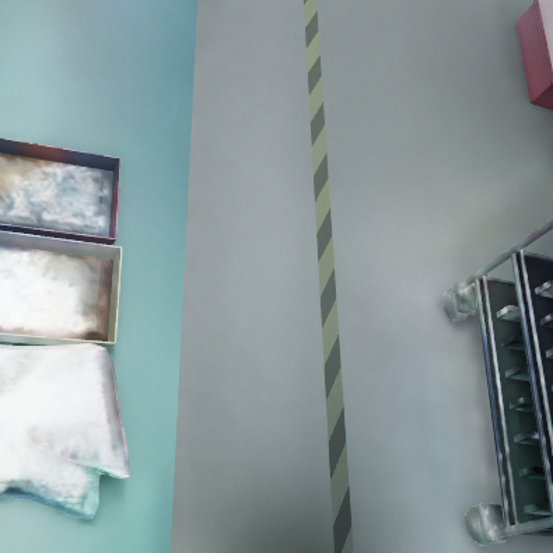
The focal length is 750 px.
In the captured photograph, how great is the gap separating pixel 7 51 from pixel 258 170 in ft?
3.43

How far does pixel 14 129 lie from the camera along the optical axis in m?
1.15

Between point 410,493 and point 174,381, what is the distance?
106.3 cm

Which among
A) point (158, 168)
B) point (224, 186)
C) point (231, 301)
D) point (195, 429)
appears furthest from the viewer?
point (224, 186)

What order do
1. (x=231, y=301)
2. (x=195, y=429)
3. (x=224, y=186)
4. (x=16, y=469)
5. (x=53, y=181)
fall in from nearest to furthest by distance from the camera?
(x=16, y=469) < (x=53, y=181) < (x=195, y=429) < (x=231, y=301) < (x=224, y=186)

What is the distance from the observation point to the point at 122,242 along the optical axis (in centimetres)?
113.5

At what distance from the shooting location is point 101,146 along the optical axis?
1190 mm

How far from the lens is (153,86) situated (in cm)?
127.6

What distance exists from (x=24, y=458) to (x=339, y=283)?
129.0cm

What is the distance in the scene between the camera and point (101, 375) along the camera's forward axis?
0.99m

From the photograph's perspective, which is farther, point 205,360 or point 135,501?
point 205,360

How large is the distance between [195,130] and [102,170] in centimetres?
100.9

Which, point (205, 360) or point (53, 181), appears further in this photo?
point (205, 360)

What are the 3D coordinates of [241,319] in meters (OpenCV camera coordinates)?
(-0.090, 0.111, 1.952)

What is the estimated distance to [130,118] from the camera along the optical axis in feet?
4.04

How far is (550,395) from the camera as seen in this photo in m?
1.78

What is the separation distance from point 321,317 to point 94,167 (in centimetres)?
101.0

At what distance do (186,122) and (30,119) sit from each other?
25.4 centimetres

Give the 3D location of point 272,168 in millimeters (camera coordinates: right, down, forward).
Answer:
(-12, -319, 2192)

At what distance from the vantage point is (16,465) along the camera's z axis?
93.5 centimetres

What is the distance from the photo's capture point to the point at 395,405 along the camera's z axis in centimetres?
201.9

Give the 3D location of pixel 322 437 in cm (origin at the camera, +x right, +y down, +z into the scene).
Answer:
(11.7, 40.4, 190.3)

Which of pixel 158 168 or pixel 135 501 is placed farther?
pixel 158 168
